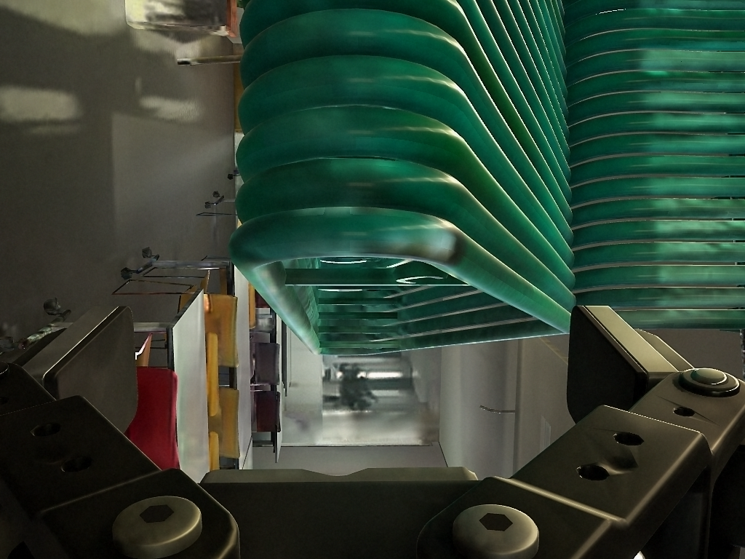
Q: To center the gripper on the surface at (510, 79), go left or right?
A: Pretty sure it's right.
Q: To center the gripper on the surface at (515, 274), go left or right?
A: Pretty sure it's right.
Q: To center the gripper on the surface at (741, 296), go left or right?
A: Pretty sure it's right.
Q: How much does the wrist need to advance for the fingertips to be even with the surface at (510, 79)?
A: Still 64 mm.
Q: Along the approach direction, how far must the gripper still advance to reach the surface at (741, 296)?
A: Estimated 153 mm.
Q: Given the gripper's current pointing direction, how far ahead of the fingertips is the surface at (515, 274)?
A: 46 mm more.
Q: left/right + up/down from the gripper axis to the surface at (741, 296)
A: Move 154 mm right and 37 mm down.
